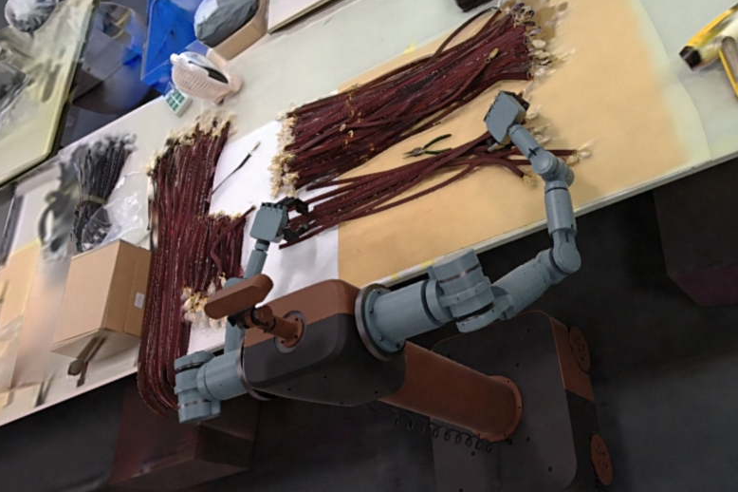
Of the two, the long maroon strap near (347, 217) and the crumpled clear film near (135, 216), the one nearest the camera is the long maroon strap.
Lengthwise, the brown cardboard box near (92, 312) comes in at around 0.4 meters.
Taking depth into account, the long maroon strap near (347, 217) and the brown cardboard box near (92, 312) are 1.0 meters apart.
